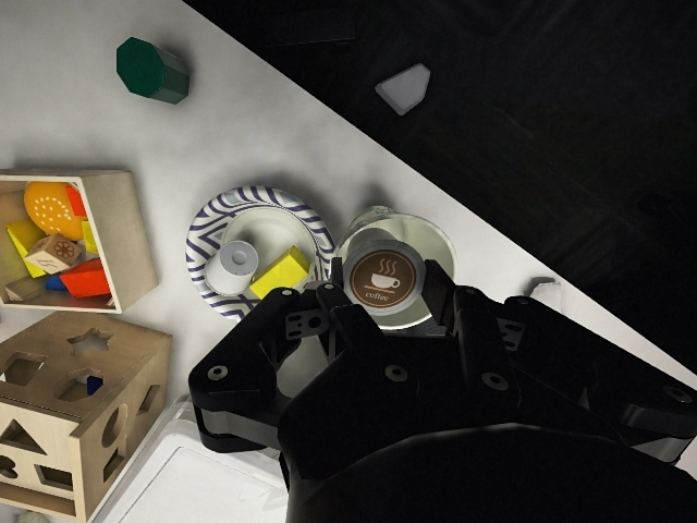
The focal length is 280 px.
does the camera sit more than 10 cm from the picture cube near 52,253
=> yes
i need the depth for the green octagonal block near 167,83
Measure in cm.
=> 20.6
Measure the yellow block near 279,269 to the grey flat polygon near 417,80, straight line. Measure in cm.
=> 82.9
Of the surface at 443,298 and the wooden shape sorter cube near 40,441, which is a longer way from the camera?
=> wooden shape sorter cube near 40,441
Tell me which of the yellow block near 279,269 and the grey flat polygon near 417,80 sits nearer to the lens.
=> yellow block
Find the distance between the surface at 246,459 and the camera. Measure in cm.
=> 23.1
